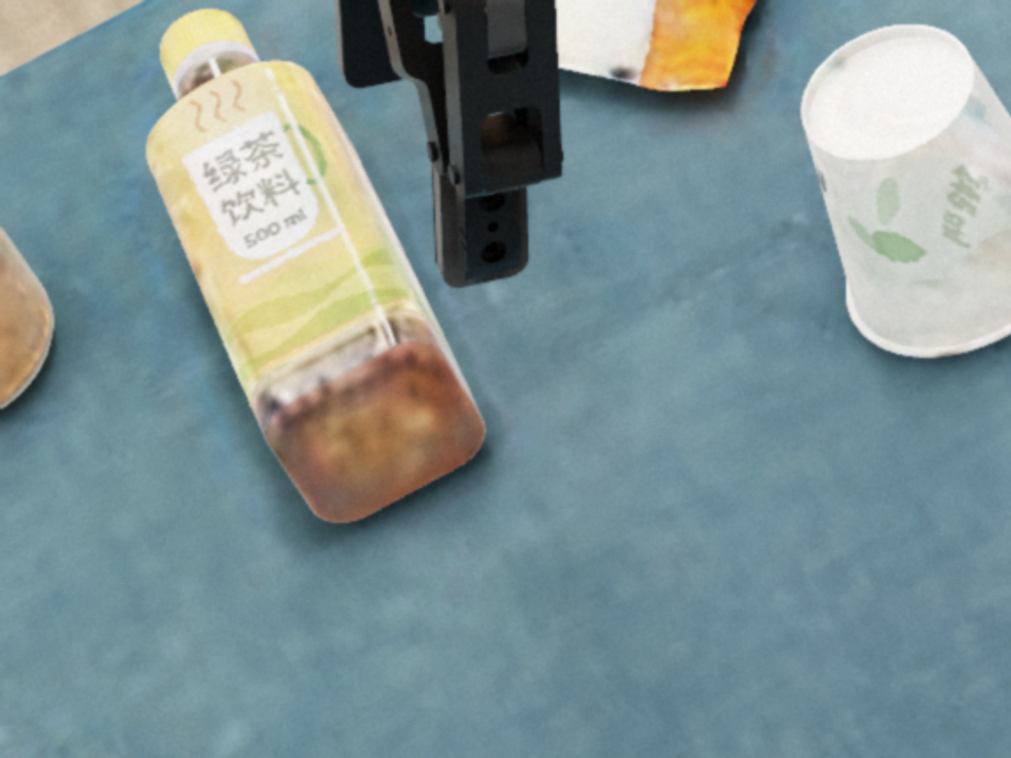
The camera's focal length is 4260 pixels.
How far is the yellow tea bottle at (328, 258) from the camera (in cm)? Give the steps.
True span ≈ 6.3 cm
Edges: (212, 315), (393, 228)
Span in pixels = √((393 − 212)² + (315 − 228)²) = 201 px
Distance = focal length × true span ÷ span in pixels = 4260 × 6.3 ÷ 201 = 133.5 cm
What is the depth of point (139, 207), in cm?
143.0
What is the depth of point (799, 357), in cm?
128.7
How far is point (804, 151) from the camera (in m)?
1.341
